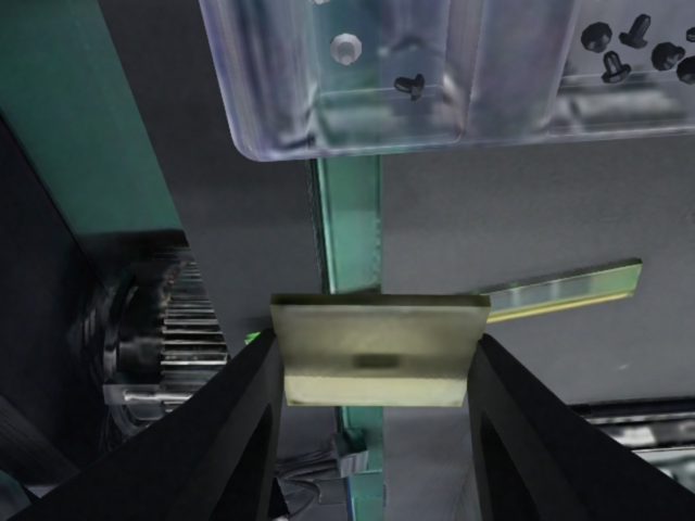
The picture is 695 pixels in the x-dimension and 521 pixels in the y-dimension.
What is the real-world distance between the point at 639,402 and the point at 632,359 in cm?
4.2

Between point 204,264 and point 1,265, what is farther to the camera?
point 1,265

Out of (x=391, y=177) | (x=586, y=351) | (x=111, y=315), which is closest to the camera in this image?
(x=391, y=177)

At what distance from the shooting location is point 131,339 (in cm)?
27.7

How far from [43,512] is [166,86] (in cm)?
9.7

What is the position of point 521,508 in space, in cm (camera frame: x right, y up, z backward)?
(2.9, -4.1, -9.5)

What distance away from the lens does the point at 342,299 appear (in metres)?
0.101

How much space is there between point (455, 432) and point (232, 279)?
14.4 centimetres

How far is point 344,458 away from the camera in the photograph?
0.892 feet

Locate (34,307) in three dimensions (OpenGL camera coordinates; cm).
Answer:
(-14.5, -2.2, -26.3)

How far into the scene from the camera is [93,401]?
31.8cm

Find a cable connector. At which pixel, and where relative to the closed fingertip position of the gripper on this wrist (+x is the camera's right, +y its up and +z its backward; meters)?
(351, 464), offset (-0.004, -0.081, -0.164)

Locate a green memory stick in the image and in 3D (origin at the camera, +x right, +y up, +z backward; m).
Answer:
(520,305), at (0.057, -0.015, -0.186)

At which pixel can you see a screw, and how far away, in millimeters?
(661, 53), 114 millimeters

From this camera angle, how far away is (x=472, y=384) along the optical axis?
111mm

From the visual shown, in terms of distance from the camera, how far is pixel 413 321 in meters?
0.103

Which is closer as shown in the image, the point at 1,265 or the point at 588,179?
the point at 588,179

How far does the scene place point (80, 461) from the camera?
299 millimetres

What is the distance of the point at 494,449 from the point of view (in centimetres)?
10.1
